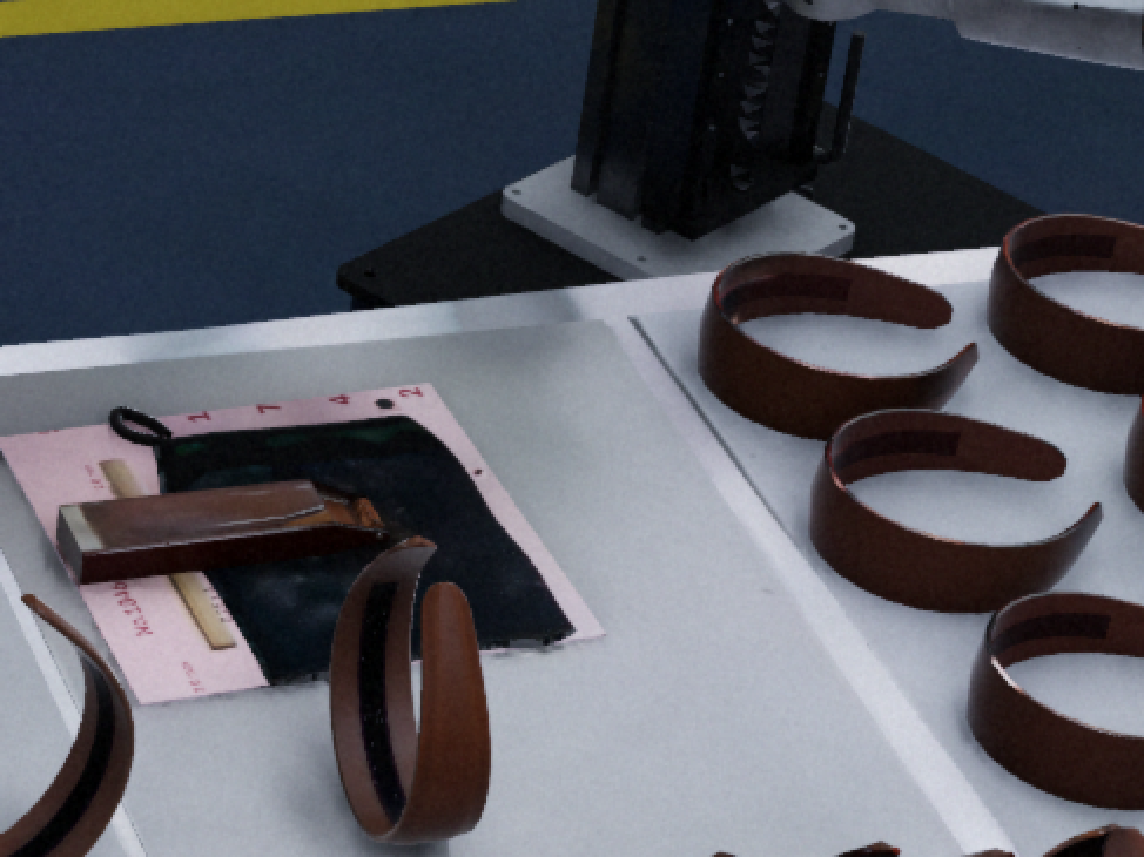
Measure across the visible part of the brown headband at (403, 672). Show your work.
Physical size ≈ 12.9 cm
Edge pixels: (388, 549), (425, 842)
Size in the image = √((425 − 388)² + (842 − 549)²) = 295 px
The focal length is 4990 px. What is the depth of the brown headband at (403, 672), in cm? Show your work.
Distance = focal length × physical size / size in the image = 4990 × 12.9 / 295 = 218.2 cm
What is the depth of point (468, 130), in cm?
429.9
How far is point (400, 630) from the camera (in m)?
2.25
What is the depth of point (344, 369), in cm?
255.4
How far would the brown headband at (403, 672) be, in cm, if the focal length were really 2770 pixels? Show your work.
Distance = focal length × physical size / size in the image = 2770 × 12.9 / 295 = 121.1 cm
